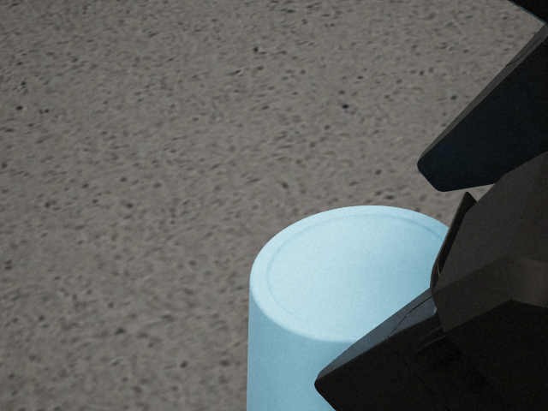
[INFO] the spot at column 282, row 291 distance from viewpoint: 46.8 cm
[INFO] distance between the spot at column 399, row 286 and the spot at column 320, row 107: 22.6 cm
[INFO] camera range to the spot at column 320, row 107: 68.3 cm
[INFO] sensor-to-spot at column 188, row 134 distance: 67.8 cm
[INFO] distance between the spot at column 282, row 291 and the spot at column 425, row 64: 24.9 cm
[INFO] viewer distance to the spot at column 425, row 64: 70.0 cm
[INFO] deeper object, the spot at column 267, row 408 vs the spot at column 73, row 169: the spot at column 73, row 169
